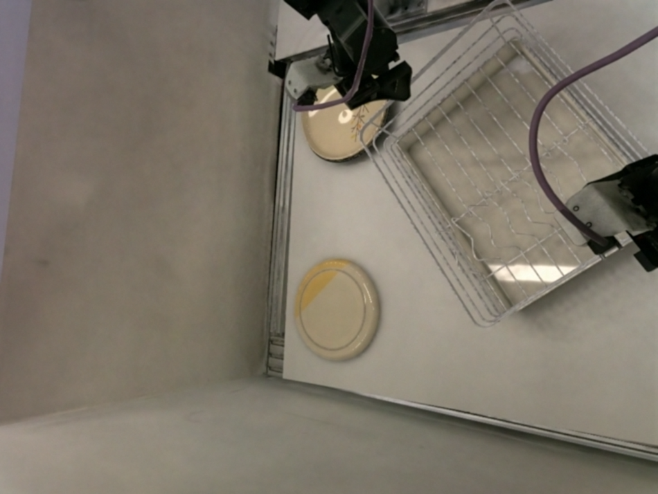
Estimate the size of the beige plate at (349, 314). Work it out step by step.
True span: about 20.8 cm
Edge pixels: (337, 258), (337, 360)
Span in pixels = 360 - 258 = 102 px
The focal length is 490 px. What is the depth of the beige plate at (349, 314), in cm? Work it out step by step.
Distance from the camera = focal length * true span / span in pixels = 490 * 20.8 / 102 = 99.9 cm
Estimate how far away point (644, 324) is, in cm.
72.4
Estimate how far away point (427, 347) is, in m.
0.916
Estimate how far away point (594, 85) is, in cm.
79.4
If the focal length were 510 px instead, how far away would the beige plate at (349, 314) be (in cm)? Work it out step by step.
Distance from the camera = focal length * true span / span in pixels = 510 * 20.8 / 102 = 104.0 cm
